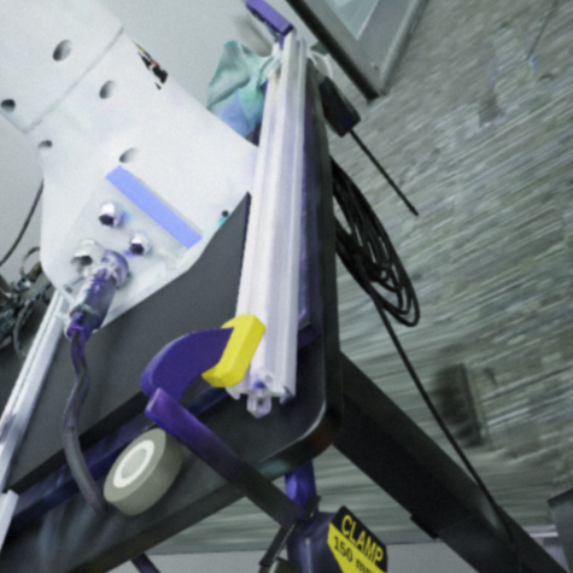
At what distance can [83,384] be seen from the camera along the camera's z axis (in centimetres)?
51.7

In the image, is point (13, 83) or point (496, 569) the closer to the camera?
point (13, 83)

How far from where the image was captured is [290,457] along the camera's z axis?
39.3 centimetres

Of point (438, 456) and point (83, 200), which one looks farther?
point (438, 456)

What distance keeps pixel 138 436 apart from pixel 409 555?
1.146 meters

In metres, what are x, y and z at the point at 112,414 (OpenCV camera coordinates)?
(-0.111, 0.081, 0.501)

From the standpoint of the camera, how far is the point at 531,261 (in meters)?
1.863

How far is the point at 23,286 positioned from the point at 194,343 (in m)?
0.604

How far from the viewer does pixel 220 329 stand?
15.72 inches

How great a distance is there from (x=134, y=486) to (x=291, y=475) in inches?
3.43

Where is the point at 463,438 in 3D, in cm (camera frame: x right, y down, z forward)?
(36.2, 31.1, 161.4)

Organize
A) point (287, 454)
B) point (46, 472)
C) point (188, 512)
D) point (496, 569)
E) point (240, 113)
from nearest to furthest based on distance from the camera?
point (287, 454), point (188, 512), point (46, 472), point (240, 113), point (496, 569)

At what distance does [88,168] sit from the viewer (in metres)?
0.580

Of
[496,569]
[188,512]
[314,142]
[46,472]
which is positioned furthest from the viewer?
[496,569]

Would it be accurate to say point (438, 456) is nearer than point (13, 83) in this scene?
No

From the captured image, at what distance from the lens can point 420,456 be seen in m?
0.778

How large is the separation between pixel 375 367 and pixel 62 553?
157.7cm

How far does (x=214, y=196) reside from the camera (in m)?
0.594

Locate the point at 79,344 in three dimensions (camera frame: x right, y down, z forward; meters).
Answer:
(-0.142, 0.040, 0.540)

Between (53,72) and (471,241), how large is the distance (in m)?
1.672

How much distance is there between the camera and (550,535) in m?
1.310

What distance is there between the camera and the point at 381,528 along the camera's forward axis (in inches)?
62.81

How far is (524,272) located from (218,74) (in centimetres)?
116.9
